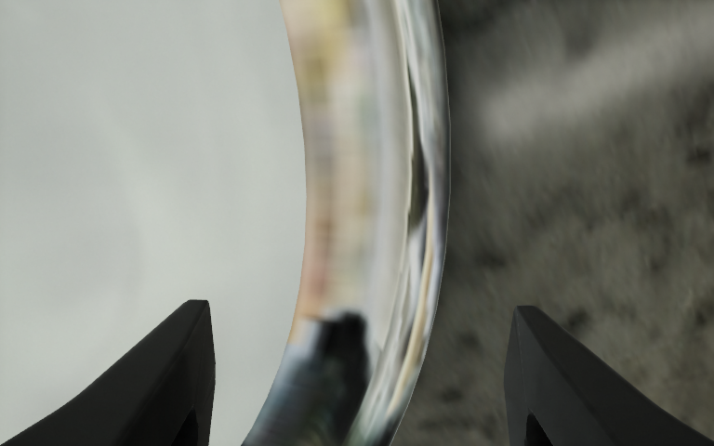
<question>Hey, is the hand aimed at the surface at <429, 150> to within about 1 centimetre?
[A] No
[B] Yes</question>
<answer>[A]</answer>
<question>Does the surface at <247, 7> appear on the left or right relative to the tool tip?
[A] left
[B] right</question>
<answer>[A]</answer>
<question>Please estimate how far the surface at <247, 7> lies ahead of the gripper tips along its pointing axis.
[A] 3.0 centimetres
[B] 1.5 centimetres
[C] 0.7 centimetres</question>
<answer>[A]</answer>
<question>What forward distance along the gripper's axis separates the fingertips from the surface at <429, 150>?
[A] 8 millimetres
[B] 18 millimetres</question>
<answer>[B]</answer>
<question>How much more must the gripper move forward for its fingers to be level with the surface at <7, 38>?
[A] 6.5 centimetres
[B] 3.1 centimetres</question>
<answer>[B]</answer>
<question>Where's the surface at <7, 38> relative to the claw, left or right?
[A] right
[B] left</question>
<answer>[B]</answer>
